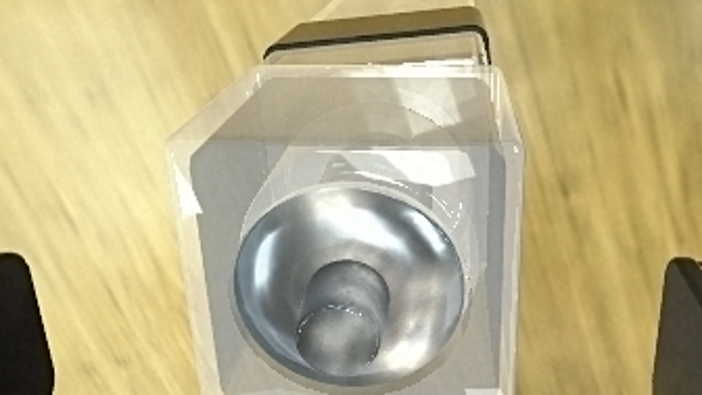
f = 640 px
> The clear plastic grinder located at <404, 153> is how far from the camera (centimeters)?
7.7 centimetres
> Given the point at <537, 389> and the point at <15, 335>, return the one closer to the camera.
the point at <15, 335>
> Which is the closer of the two, the point at <680, 24> or the point at <86, 379>?
the point at <680, 24>
> Estimate the camera's range to the point at <527, 113>. Measure in centimeters.
22.7 centimetres
